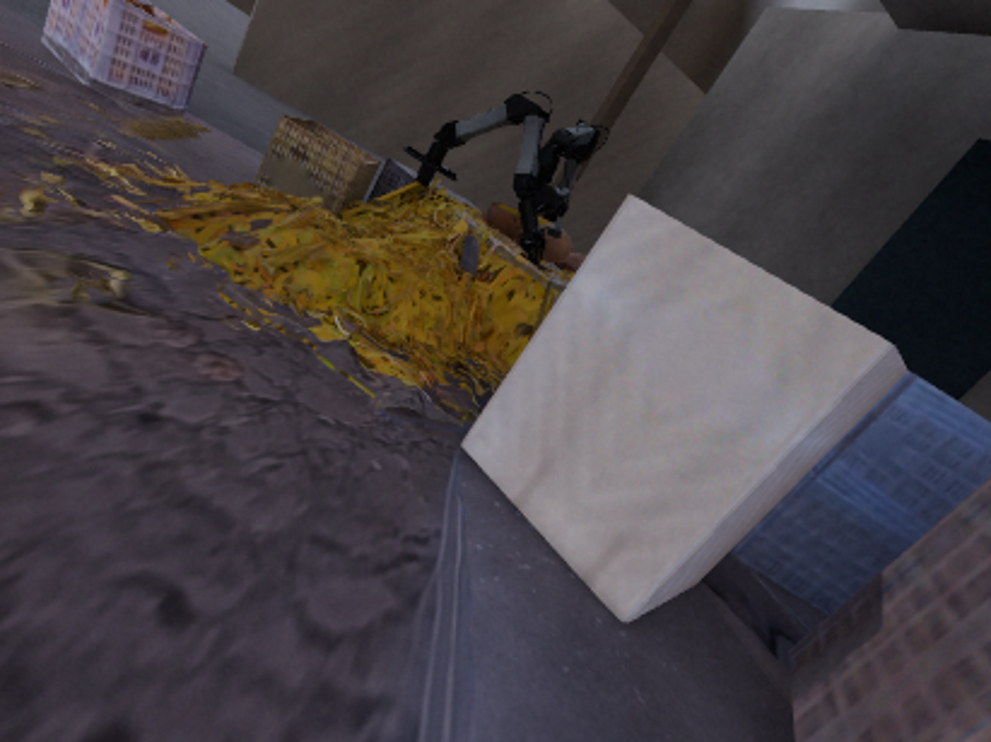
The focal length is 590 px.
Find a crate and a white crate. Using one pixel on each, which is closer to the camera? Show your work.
Crate: at (729, 352), depth ≈ 93.2 cm
White crate: at (90, 37), depth ≈ 204.2 cm
Compare the depths: 93.2 < 204.2
Closer: crate
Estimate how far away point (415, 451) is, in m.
1.19
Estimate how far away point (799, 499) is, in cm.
139.9
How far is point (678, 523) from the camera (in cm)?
97.1
